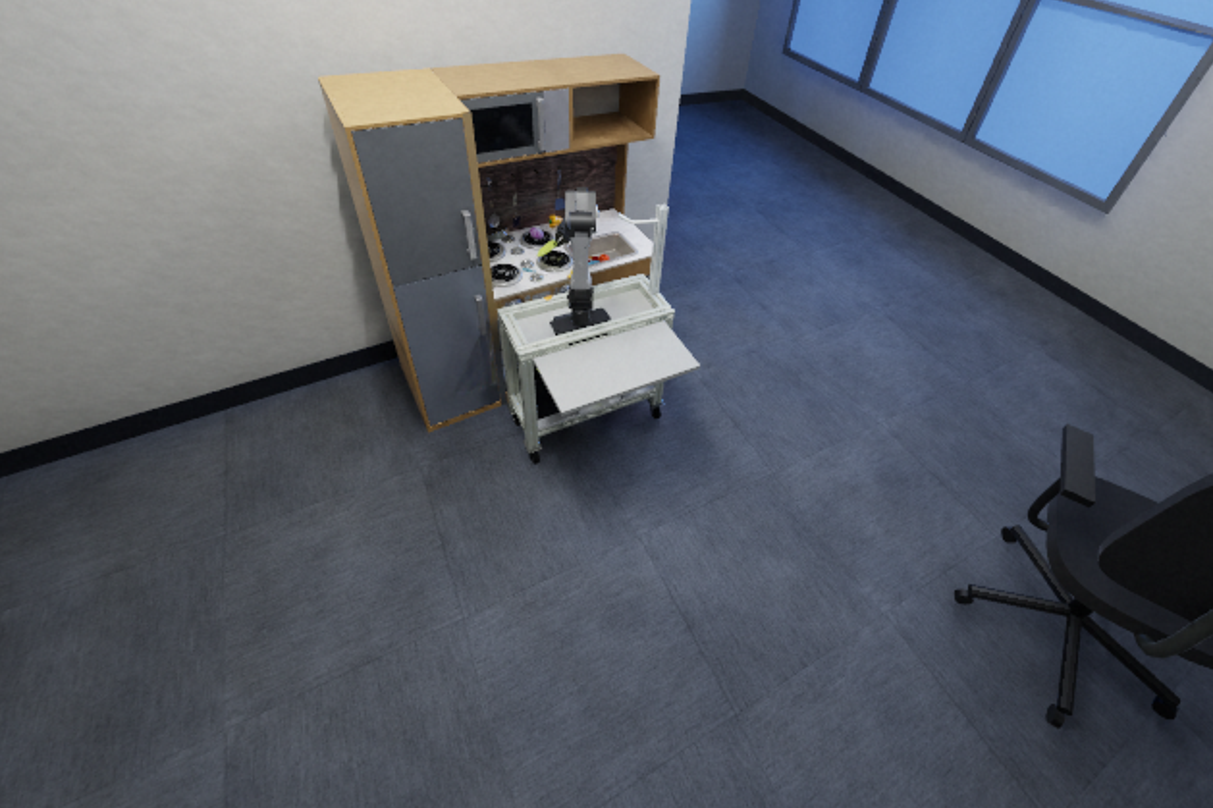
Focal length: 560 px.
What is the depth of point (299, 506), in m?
1.927
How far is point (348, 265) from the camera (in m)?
2.123
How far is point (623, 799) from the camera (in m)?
1.431
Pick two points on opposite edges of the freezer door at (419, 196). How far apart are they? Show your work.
Physical size ≈ 27.7 cm
Edges: (372, 208), (470, 185)
Size in the image = √((470 - 372)² + (208 - 185)²) = 101 px
